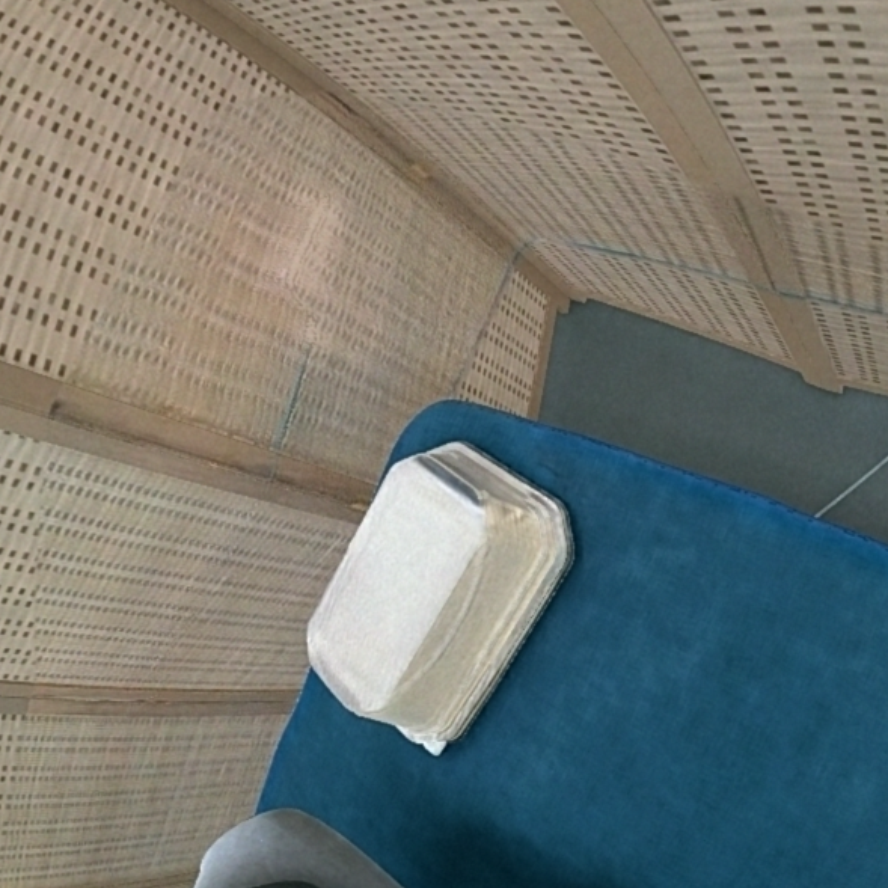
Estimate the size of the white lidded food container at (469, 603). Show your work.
Physical size ≈ 17.6 cm
Edges: (356, 714), (505, 471)
Size in pixels = √((505 - 356)² + (714 - 471)²) = 285 px
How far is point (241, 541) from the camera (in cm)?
84.0
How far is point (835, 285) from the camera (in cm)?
67.6
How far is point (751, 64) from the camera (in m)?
0.393
